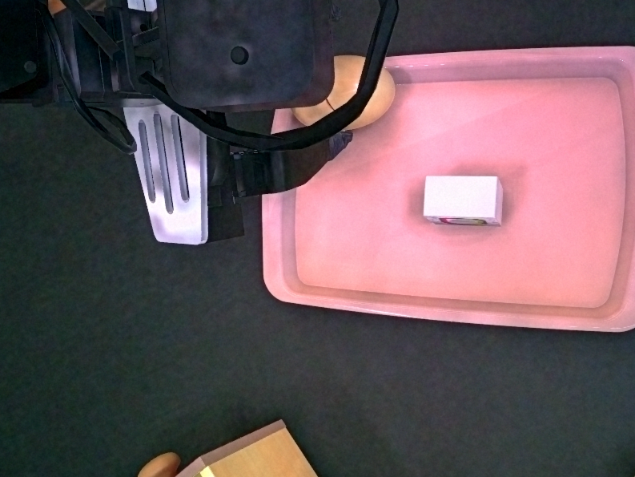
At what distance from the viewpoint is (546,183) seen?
1.024ft

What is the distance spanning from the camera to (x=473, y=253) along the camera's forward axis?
323 mm

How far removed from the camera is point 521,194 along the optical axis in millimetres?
316

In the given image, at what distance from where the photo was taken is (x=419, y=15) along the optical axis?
35.2 centimetres

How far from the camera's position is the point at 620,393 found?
0.291m

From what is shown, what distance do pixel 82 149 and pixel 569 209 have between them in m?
0.343

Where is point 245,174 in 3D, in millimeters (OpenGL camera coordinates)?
(-32, 29, -263)

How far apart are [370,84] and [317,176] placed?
207 mm

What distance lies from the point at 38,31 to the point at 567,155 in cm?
25.6

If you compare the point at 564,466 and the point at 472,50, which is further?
the point at 472,50

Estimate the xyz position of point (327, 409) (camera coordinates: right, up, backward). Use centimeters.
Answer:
(0.6, -10.3, -35.0)

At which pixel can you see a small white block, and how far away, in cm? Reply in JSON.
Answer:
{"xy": [470, 207], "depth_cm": 28.9}

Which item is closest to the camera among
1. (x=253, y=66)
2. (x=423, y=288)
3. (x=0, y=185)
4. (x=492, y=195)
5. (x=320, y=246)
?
(x=253, y=66)

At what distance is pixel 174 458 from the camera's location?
320mm

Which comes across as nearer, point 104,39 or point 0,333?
point 104,39

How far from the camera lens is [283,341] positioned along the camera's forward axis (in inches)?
14.36

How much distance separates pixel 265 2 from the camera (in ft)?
0.540

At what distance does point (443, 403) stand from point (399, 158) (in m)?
0.145
